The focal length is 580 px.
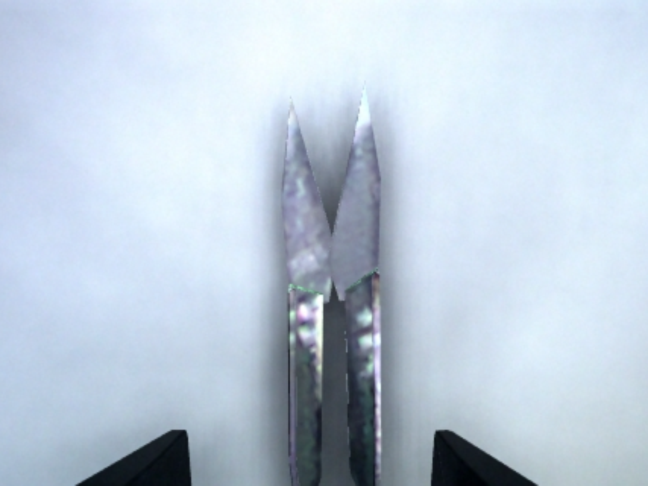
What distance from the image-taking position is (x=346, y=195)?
0.12 metres

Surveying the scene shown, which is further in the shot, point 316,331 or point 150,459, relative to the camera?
point 316,331

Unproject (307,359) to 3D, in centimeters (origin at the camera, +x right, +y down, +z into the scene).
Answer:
(-0.3, 2.4, 11.9)

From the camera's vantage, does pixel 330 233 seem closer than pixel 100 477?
No

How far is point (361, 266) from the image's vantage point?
0.12m

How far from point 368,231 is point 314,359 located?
28 mm

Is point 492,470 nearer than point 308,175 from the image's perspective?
Yes

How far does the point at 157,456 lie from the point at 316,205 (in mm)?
56

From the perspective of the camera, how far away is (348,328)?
0.12 m

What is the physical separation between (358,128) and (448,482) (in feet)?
0.22

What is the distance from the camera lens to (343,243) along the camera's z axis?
0.12m

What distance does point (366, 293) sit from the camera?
117 mm

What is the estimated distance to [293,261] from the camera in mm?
119

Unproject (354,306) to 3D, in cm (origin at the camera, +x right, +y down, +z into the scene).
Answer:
(0.6, 1.3, 11.7)

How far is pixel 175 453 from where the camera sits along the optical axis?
3.67 inches

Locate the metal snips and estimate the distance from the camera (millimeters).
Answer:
(310, 292), 118 millimeters

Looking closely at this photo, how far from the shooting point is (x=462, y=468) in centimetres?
8.3
